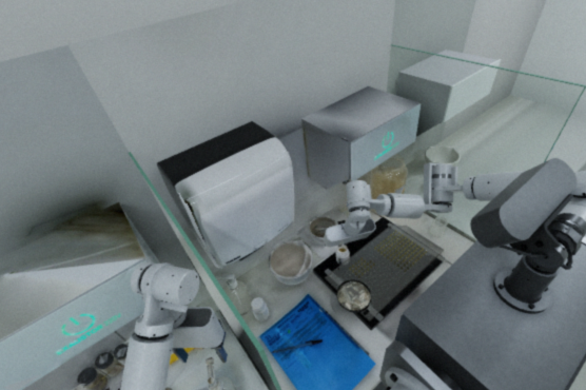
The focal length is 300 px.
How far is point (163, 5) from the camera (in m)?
0.620
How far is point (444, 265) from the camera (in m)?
1.157
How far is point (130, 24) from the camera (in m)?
0.601
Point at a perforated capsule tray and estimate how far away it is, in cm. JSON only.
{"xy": [387, 288], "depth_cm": 105.0}
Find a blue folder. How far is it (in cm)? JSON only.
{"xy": [306, 368], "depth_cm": 92.8}
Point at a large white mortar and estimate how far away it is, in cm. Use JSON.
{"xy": [285, 265], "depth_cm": 120.9}
